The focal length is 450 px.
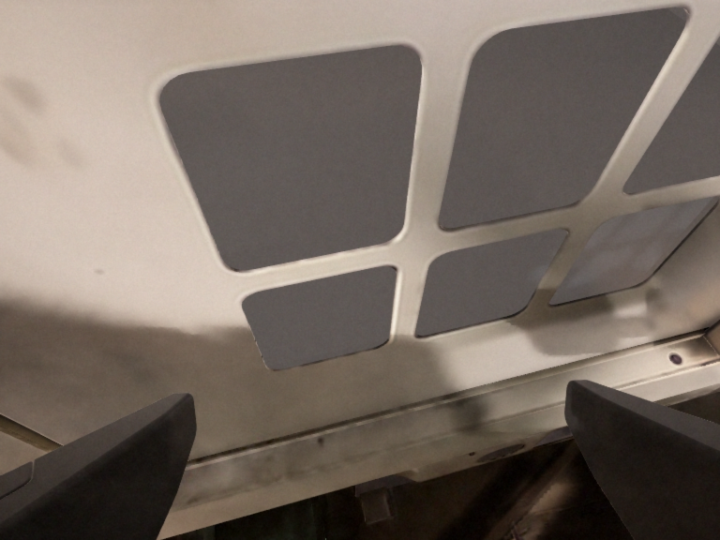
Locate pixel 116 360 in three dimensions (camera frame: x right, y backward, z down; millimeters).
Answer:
(-120, -221, 45)

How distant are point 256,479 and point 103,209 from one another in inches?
11.36

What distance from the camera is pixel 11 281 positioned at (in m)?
0.163

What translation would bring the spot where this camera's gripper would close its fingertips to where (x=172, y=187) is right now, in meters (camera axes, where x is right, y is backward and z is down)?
(-0.067, -0.043, -0.060)

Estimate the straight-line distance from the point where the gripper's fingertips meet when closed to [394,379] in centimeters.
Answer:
23.8

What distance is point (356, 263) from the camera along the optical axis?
0.682 ft

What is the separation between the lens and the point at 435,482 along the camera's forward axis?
112.6 centimetres

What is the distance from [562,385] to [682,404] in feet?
3.689

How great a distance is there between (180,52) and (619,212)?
0.214 meters

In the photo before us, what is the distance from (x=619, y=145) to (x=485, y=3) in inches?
3.98

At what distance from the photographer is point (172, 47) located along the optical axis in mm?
114

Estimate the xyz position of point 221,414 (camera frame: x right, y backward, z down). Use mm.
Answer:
(-95, -308, 100)

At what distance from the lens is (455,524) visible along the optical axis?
1071mm

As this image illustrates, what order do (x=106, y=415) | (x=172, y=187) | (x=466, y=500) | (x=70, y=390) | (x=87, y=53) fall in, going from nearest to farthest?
(x=87, y=53), (x=172, y=187), (x=70, y=390), (x=106, y=415), (x=466, y=500)

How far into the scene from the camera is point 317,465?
0.371m

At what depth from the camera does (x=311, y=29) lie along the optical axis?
119mm

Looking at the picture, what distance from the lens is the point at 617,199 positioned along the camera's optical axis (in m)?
0.220

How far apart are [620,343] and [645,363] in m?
0.043

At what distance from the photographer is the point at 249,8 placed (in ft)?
0.365

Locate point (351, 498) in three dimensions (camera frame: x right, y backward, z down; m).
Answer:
(-0.022, -1.104, 0.563)

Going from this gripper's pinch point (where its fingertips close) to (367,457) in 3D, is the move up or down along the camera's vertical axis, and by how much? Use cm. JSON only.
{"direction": "down", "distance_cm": 12.6}

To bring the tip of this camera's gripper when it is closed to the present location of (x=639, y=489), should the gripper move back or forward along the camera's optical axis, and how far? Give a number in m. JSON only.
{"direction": "back", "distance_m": 0.024}

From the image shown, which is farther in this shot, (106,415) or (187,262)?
(106,415)

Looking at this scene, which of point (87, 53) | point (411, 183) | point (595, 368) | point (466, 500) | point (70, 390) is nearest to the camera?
point (87, 53)

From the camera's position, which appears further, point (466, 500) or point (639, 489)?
point (466, 500)

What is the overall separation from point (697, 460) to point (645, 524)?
0.065ft

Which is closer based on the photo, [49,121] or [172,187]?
[49,121]
